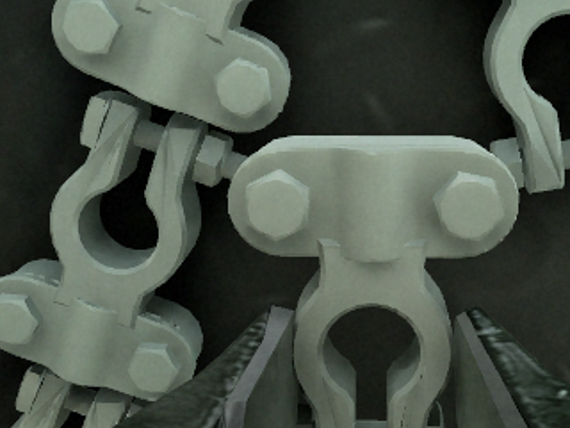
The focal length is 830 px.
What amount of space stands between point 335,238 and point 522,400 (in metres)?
0.049

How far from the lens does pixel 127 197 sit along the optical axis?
187 mm

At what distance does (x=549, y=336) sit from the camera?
183 millimetres

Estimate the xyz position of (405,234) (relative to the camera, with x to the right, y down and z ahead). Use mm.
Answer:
(20, 3, 135)

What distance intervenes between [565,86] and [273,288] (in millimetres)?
77

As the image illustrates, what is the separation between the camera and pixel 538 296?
0.181m

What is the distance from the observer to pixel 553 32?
166mm

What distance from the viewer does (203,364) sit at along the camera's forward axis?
19.6 cm

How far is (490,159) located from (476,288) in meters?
0.058

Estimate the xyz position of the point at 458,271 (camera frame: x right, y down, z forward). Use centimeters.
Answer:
(3.9, 1.3, 18.2)

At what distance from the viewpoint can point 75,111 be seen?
183 mm

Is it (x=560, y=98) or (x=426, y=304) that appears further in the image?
(x=560, y=98)

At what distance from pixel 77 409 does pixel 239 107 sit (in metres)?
0.080

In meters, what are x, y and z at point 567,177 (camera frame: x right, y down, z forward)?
(0.060, -0.008, 0.173)

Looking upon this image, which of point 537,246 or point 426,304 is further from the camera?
point 537,246

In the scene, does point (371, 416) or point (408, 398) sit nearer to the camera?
point (408, 398)

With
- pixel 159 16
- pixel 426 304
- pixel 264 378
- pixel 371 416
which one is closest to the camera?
pixel 264 378

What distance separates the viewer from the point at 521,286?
0.593 feet

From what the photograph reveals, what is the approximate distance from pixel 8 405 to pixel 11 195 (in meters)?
0.053

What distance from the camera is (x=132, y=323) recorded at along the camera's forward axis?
0.585 feet

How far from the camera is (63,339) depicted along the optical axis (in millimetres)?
180

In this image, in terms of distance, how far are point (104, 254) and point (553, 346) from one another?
0.101 meters

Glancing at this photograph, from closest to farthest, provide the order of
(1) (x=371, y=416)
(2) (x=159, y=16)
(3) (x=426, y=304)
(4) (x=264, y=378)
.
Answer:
(4) (x=264, y=378)
(3) (x=426, y=304)
(2) (x=159, y=16)
(1) (x=371, y=416)
